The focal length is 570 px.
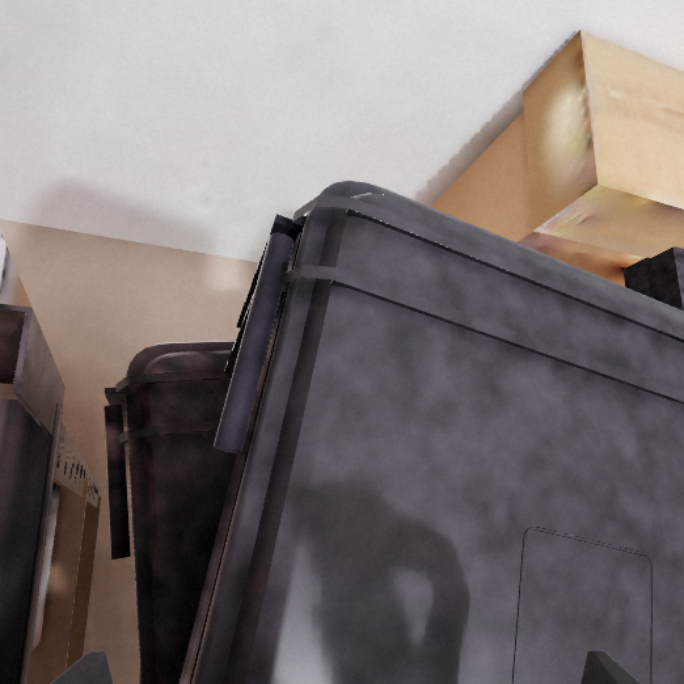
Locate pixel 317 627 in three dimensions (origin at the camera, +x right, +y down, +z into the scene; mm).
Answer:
(-6, 68, 134)

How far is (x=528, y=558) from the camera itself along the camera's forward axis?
0.158 metres

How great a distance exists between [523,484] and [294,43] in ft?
2.253

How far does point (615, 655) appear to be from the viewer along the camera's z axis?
15.8 cm

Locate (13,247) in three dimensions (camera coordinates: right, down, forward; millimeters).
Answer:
(-623, -179, 1110)

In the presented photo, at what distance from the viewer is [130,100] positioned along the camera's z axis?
0.807m

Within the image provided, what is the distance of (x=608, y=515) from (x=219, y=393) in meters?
0.172

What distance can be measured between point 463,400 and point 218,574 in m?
0.083

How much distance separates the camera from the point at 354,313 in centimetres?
16.2

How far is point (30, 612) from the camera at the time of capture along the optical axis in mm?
250

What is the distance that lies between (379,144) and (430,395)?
790mm

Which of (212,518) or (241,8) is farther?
(241,8)

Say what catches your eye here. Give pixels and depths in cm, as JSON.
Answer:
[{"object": "black metal shelf rack", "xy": [68, 484], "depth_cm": 45.5}]

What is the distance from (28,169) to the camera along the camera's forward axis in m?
0.965

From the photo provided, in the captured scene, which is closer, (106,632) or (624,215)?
(624,215)

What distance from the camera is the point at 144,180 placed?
0.987 metres

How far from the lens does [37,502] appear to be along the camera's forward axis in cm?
26.1
